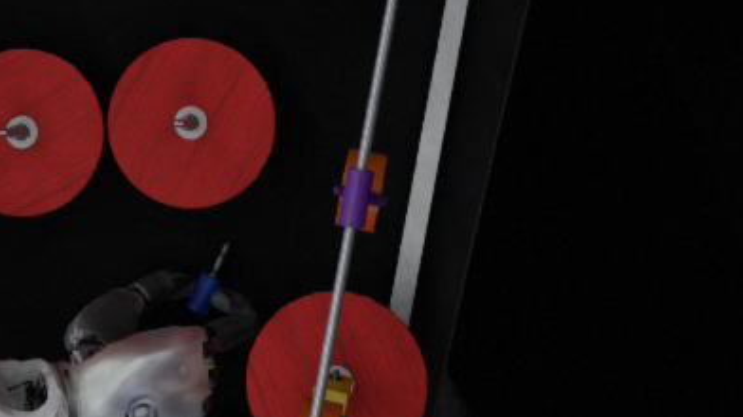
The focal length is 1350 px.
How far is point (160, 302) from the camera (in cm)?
98.5
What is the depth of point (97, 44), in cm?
104.9
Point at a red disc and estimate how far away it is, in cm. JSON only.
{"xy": [173, 156], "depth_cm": 98.5}
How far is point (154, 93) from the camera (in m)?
0.990
